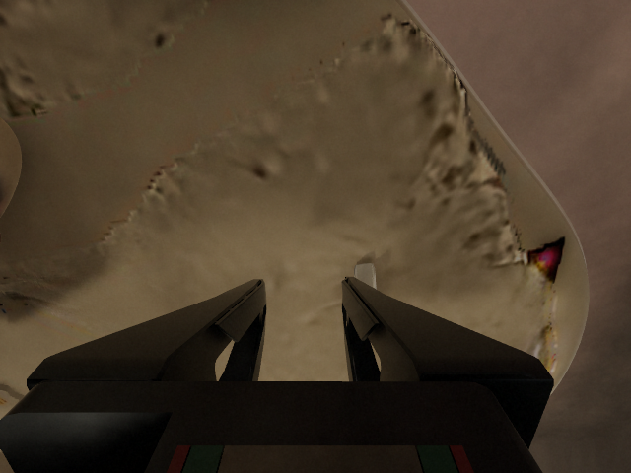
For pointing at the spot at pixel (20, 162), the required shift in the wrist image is up.
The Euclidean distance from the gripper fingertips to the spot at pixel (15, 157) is 12.5 centimeters.
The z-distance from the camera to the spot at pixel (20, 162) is 12.5 centimeters.
